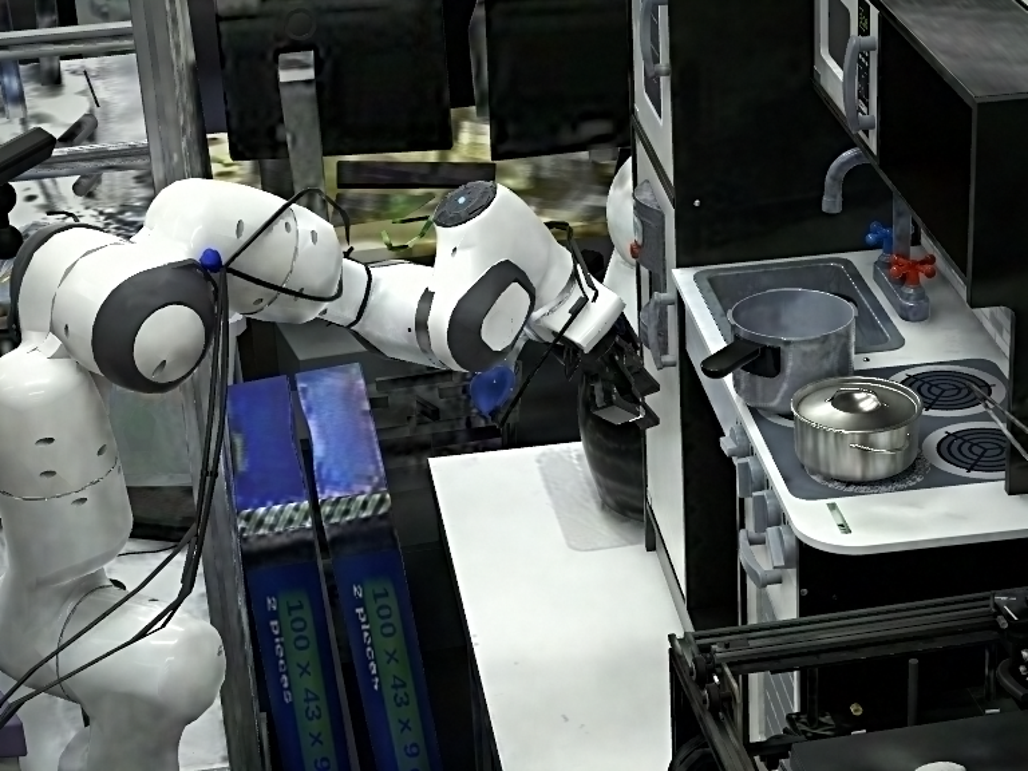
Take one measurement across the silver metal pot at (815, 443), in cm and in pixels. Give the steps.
Real size ≈ 11.1 cm
Edges: (795, 444), (918, 447)
Apparent size = √((918 − 795)² + (447 − 444)²) = 123 px
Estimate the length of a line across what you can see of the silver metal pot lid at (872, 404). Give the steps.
Real size ≈ 12.0 cm
Edges: (791, 404), (923, 404)
Apparent size = 923 − 791 = 132 px
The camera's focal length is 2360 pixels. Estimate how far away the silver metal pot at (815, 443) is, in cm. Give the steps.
Distance from the camera = focal length × real size / apparent size = 2360 × 11.1 / 123 = 213.0 cm
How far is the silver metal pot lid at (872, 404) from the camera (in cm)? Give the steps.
Distance from the camera = focal length × real size / apparent size = 2360 × 12.0 / 132 = 214.5 cm
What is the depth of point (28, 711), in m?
3.08
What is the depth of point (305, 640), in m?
3.01
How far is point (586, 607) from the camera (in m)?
3.00
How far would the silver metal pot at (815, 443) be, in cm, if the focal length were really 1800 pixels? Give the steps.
Distance from the camera = focal length × real size / apparent size = 1800 × 11.1 / 123 = 162.4 cm
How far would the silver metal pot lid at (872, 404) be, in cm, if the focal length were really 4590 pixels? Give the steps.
Distance from the camera = focal length × real size / apparent size = 4590 × 12.0 / 132 = 417.3 cm
